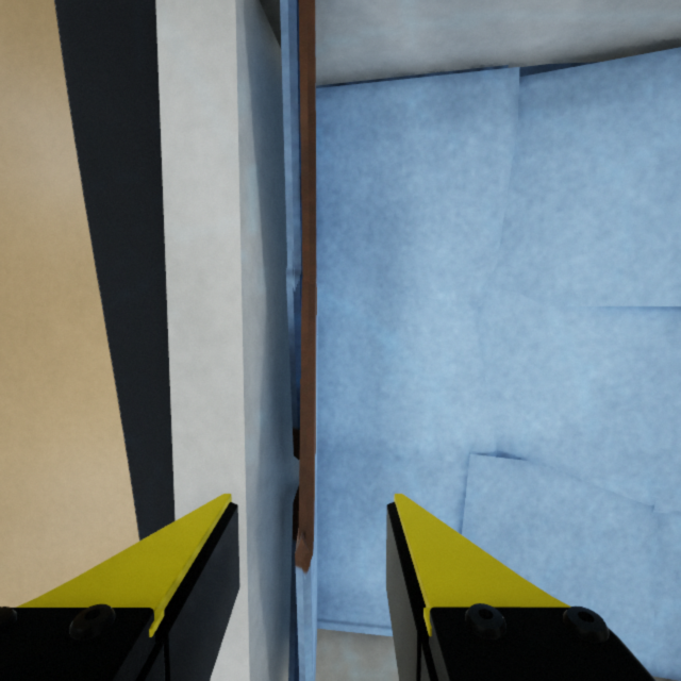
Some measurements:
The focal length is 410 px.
The displacement from the fingertips to point (533,66) in the end-effector frame is 3.1 inches to the right, 5.5 inches up and 3.3 inches forward.
Between point (627,358) and point (628,640), the closer to the fingers is point (627,358).
